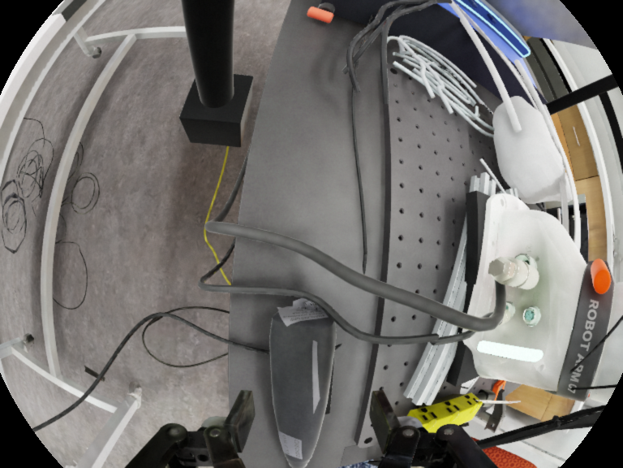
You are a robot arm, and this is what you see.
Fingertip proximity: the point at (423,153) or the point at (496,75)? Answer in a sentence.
Of the point at (496,75) and the point at (423,153), the fingertips are closer to the point at (423,153).
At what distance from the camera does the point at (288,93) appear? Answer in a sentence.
Measured from the camera, the point at (288,93) is 20.2 cm away.
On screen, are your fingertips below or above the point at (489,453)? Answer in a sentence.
In the image, the fingertips are above the point at (489,453).
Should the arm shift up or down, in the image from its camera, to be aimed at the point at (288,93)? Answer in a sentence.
To line up on the point at (288,93), the camera view shows the gripper should go up.
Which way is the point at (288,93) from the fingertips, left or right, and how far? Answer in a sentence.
The left/right gap between the gripper fingers and the point at (288,93) measures 2.3 cm left.
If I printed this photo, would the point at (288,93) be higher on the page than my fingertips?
Yes.
